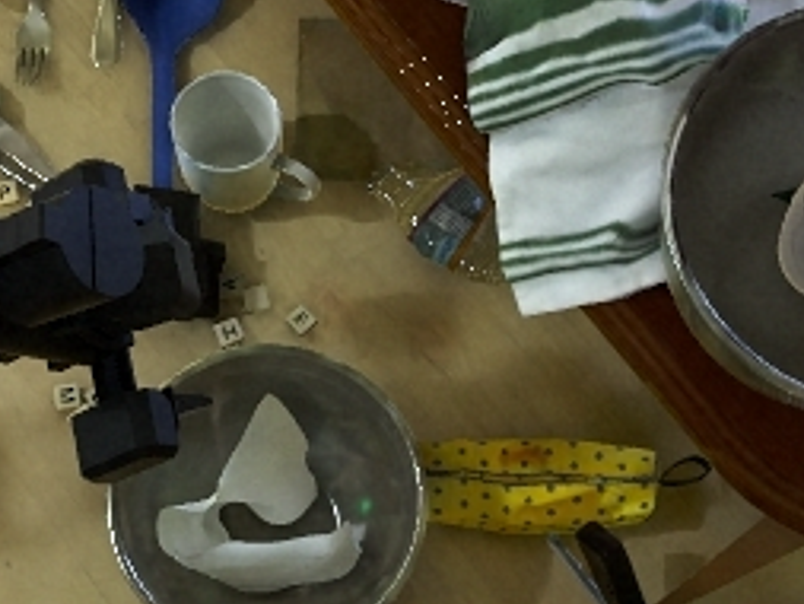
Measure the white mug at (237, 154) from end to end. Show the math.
Physical size ≈ 10.4 cm
Endpoints: (197, 78), (262, 199)
Size in the image = √((262 − 197)² + (199 − 78)²) = 137 px
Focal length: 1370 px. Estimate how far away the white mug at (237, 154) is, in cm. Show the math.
Distance = focal length × physical size / size in the image = 1370 × 10.4 / 137 = 104.0 cm
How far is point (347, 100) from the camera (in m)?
1.132
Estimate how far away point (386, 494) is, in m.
1.008
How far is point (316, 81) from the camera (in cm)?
113.6
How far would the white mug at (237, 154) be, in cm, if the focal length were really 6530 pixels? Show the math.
Distance = focal length × physical size / size in the image = 6530 × 10.4 / 137 = 495.7 cm
